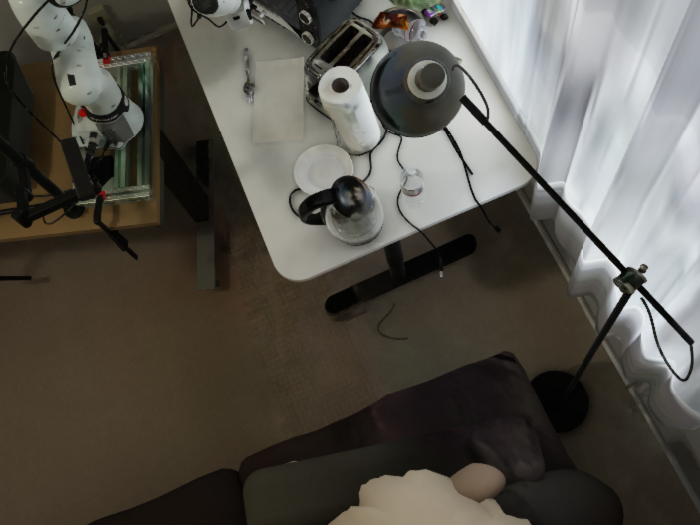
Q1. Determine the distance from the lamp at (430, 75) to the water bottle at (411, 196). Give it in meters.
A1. 0.60 meters

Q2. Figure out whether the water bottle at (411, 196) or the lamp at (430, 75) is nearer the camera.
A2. the lamp

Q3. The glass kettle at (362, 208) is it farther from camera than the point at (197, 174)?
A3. no

